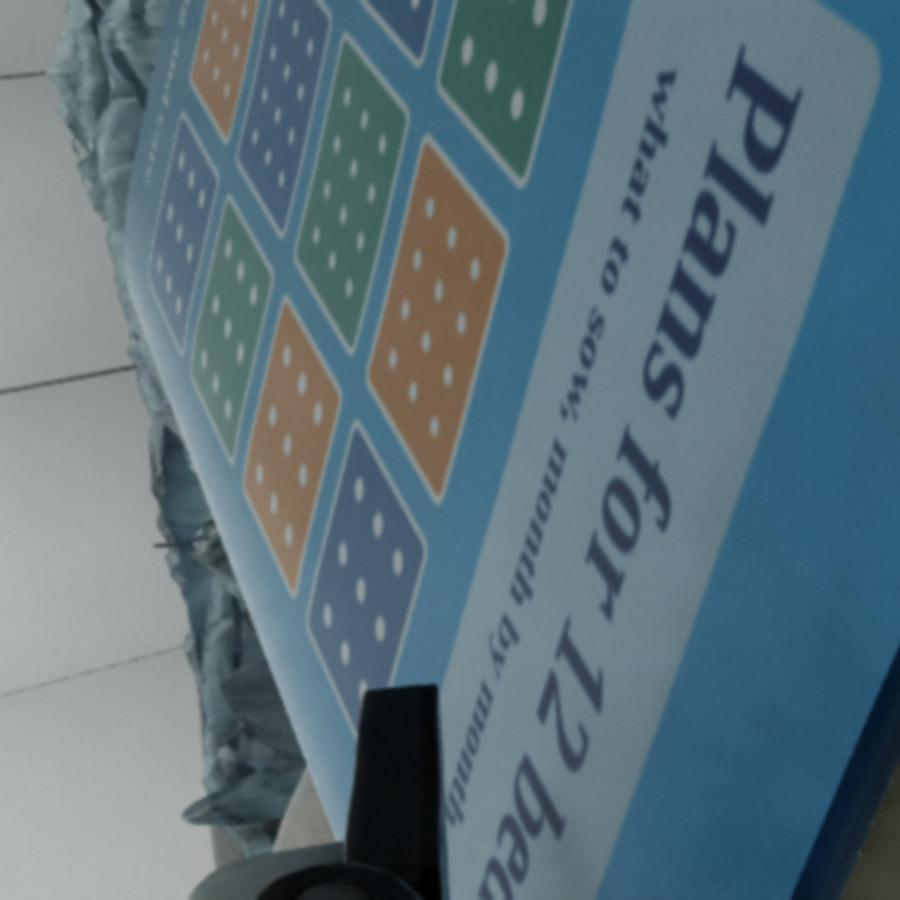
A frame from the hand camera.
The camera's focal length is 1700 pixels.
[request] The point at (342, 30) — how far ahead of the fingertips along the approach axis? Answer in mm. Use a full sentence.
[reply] The forward offset of the point at (342, 30) from the gripper's fingertips along the approach axis is 83 millimetres.
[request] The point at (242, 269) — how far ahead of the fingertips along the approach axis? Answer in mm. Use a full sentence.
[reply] The forward offset of the point at (242, 269) from the gripper's fingertips along the approach axis is 112 millimetres.
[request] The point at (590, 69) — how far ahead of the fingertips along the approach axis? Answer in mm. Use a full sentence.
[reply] The forward offset of the point at (590, 69) from the gripper's fingertips along the approach axis is 13 millimetres.
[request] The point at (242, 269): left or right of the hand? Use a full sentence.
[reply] Compared with the jaws, the point at (242, 269) is off to the left.
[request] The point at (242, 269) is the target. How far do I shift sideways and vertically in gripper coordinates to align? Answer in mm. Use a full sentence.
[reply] To line the gripper up with the point at (242, 269) in its own frame, it should move 61 millimetres left and 32 millimetres up.
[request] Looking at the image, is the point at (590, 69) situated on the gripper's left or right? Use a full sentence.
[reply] To bring the tool in line with the point at (590, 69), nudge it left.
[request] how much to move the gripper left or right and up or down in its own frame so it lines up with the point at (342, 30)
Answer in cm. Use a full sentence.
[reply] The sideways and vertical offset from the gripper's axis to the point at (342, 30) is 4.3 centimetres left and 6.8 centimetres up.
